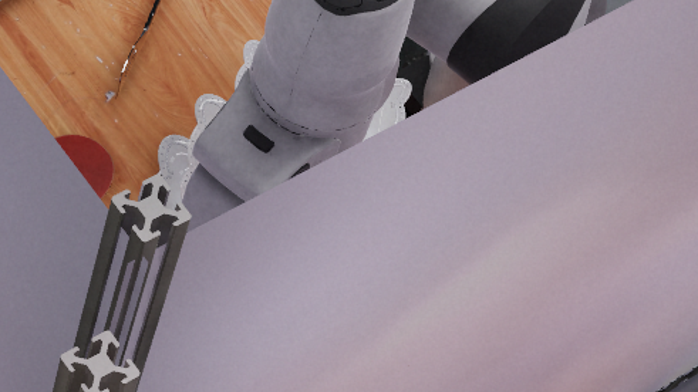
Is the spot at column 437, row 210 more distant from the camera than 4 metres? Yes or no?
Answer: no
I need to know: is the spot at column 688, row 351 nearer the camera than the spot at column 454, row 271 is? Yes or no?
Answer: no
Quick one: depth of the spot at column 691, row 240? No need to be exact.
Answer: ~1.9 metres
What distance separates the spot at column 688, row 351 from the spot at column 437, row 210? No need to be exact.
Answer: ~0.8 metres
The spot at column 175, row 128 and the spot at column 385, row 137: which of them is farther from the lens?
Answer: the spot at column 175, row 128
